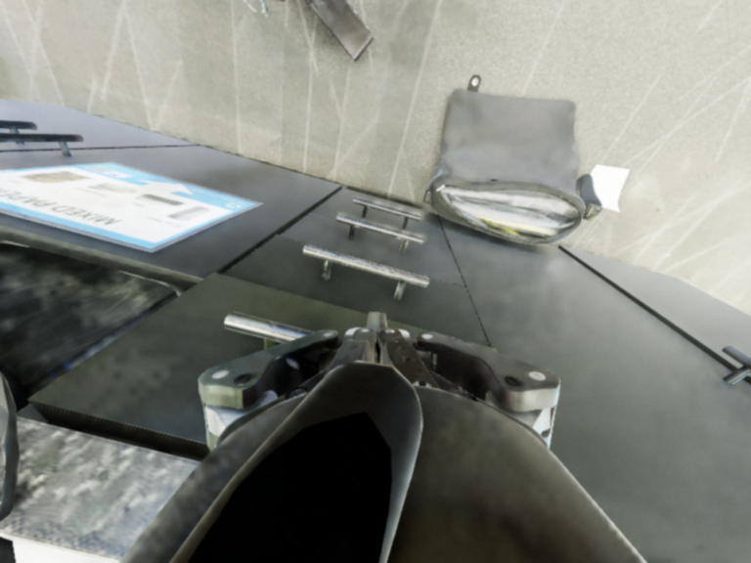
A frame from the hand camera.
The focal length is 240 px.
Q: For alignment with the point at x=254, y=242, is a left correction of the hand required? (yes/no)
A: Yes
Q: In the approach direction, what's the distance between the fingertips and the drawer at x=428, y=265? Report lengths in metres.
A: 0.25 m
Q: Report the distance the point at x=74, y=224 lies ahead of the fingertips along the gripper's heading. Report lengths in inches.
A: 4 in
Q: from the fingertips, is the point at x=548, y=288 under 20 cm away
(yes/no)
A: No
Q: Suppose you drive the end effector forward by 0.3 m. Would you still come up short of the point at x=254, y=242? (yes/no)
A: No
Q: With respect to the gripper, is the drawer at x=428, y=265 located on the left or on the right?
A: Right
